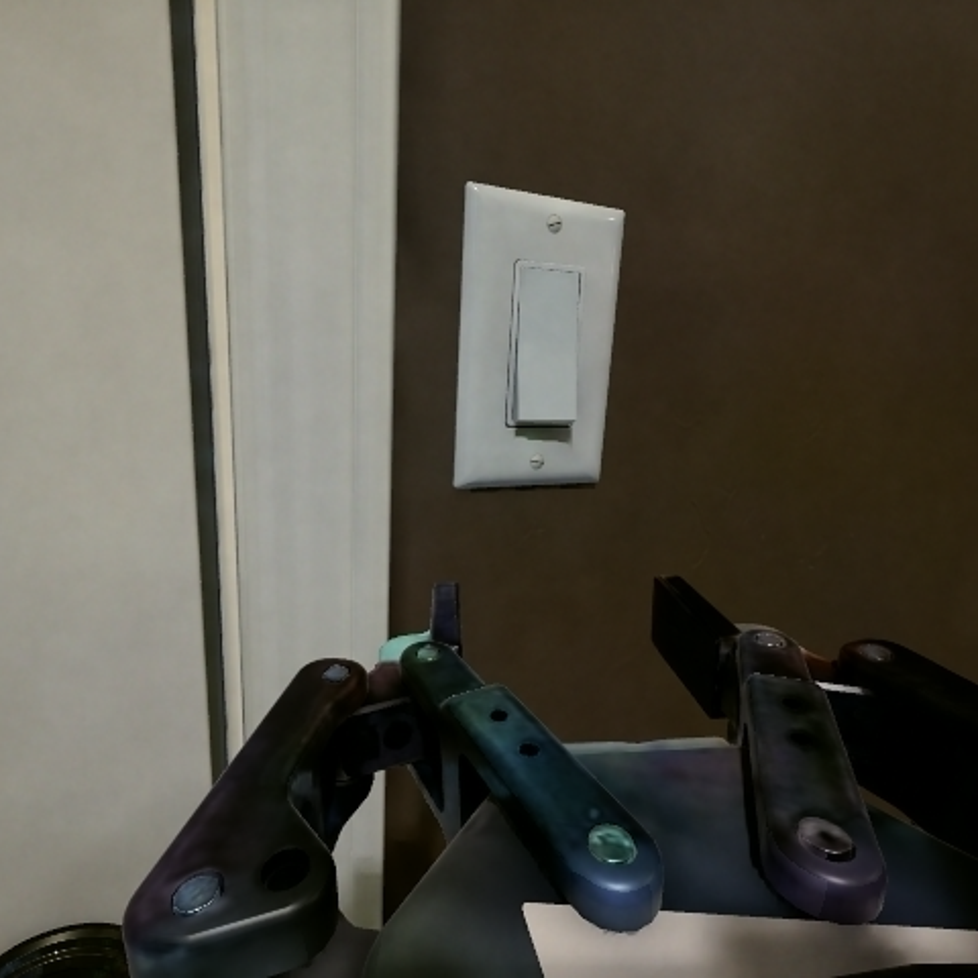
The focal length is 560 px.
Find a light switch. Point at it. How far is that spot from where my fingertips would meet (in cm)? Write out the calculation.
Where the fingertips would meet: at (553, 602), depth ≈ 16.8 cm
Light switch: at (551, 320), depth ≈ 23.2 cm
Forward = object depth − fingertip depth = 23.2 − 16.8 = 6.4 cm
Right of the fingertips ≈ 1.1 cm
Down from the fingertips ≈ -10.3 cm
Distance = √(forward² + right² + down²) = √(6.4² + 1.1² + (-10.3)²) = 12.2 cm
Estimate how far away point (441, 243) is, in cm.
21.5
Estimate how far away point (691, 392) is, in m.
0.279
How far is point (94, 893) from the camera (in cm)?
21.5
